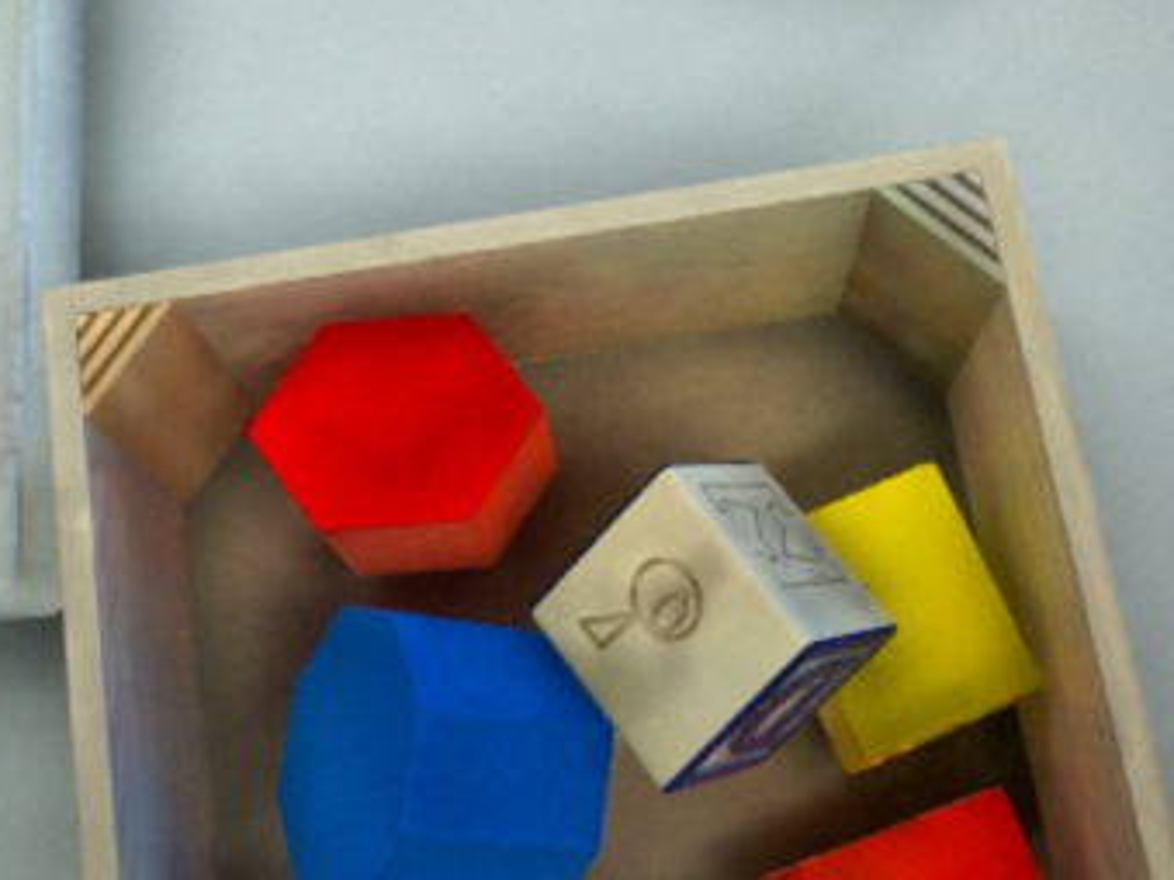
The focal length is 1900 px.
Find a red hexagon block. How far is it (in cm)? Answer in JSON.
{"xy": [375, 410], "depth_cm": 26.6}
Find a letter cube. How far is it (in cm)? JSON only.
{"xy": [711, 680], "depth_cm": 23.8}
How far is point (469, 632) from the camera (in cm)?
24.7
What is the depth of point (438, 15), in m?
0.33
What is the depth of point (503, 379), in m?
0.27
